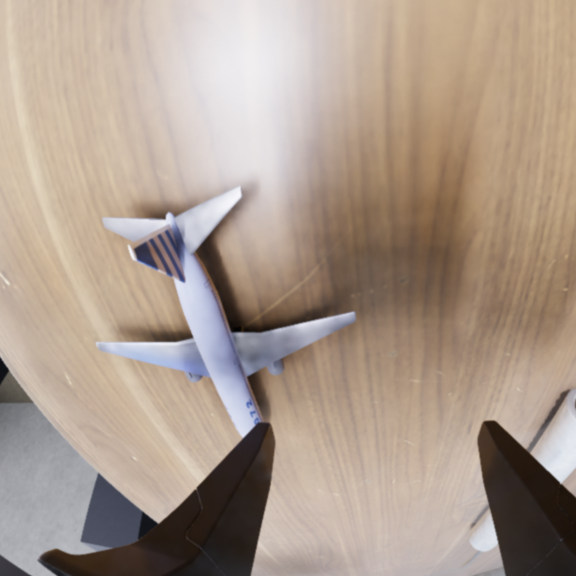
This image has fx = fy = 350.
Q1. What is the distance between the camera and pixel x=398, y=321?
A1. ~16.3 cm.

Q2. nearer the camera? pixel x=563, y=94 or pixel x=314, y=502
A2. Pixel x=563, y=94.

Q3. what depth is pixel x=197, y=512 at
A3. ~6.9 cm.

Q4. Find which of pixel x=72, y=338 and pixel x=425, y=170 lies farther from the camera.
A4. Pixel x=72, y=338.

